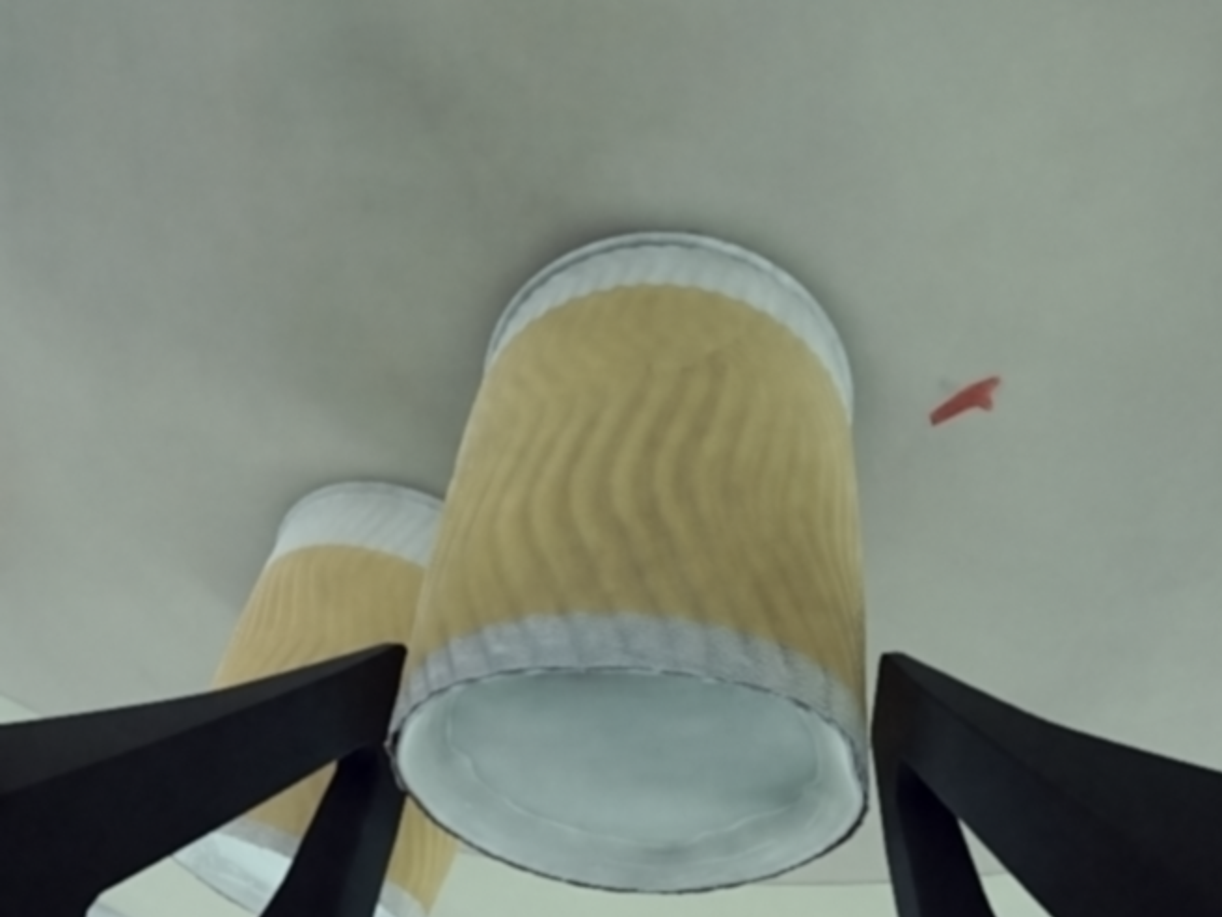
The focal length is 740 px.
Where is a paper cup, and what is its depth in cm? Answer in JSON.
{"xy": [634, 707], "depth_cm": 6.9}
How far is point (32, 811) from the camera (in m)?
0.026
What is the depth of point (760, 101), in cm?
11.3
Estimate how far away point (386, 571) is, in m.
0.133
